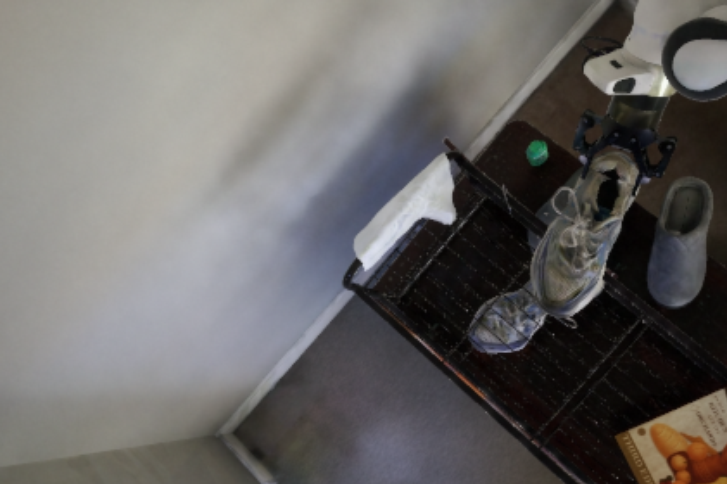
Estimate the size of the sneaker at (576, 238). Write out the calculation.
Physical size ≈ 26.0 cm
Edges: (547, 313), (611, 152)
Size in the image = √((611 - 547)² + (313 - 152)²) = 173 px
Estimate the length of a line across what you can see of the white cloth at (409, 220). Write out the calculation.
Physical size ≈ 19.9 cm
Edges: (362, 264), (452, 182)
Size in the image = √((452 - 362)² + (264 - 182)²) = 122 px
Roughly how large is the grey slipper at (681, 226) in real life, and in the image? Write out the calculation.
Physical size ≈ 26.0 cm
Edges: (672, 309), (687, 176)
Size in the image = √((687 - 672)² + (309 - 176)²) = 134 px
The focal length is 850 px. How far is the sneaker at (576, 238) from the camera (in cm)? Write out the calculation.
Depth = focal length · physical size / size in the image = 850 · 26.0 / 173 = 127.7 cm
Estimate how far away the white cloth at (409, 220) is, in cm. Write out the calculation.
Depth = focal length · physical size / size in the image = 850 · 19.9 / 122 = 138.6 cm
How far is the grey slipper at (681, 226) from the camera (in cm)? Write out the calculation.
Depth = focal length · physical size / size in the image = 850 · 26.0 / 134 = 164.9 cm
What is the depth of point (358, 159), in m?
1.965
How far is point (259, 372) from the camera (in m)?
2.524
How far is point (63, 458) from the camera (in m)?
1.865
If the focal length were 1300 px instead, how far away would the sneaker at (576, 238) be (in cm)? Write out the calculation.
Depth = focal length · physical size / size in the image = 1300 · 26.0 / 173 = 195.4 cm
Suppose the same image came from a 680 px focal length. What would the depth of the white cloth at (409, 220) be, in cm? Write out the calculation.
Depth = focal length · physical size / size in the image = 680 · 19.9 / 122 = 110.9 cm
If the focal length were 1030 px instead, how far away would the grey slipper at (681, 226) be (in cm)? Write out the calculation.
Depth = focal length · physical size / size in the image = 1030 · 26.0 / 134 = 199.9 cm
